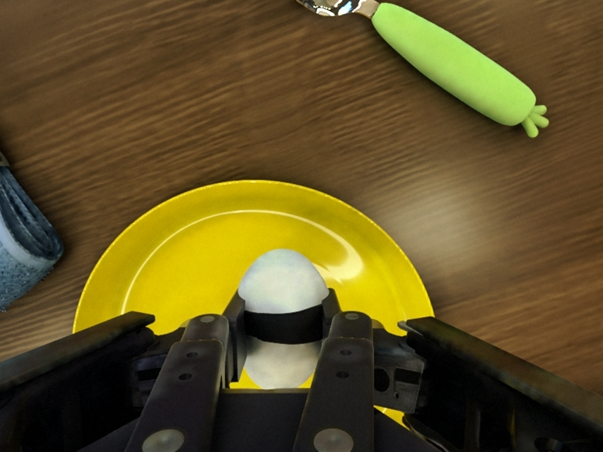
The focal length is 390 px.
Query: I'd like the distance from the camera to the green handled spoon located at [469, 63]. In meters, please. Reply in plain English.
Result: The green handled spoon located at [469, 63] sits 0.18 meters from the camera.
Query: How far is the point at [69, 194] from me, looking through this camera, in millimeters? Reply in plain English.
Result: From the lens, the point at [69, 194] is about 202 millimeters away.
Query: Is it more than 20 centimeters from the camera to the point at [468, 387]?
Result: no
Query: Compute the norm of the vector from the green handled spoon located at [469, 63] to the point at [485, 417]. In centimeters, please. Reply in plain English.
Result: The Euclidean distance from the green handled spoon located at [469, 63] to the point at [485, 417] measures 15 centimeters.
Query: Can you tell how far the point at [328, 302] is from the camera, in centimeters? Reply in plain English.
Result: From the viewpoint of this photo, the point at [328, 302] is 14 centimeters away.
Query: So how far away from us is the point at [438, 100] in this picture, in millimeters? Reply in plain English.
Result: The z-distance from the camera to the point at [438, 100] is 196 millimeters.
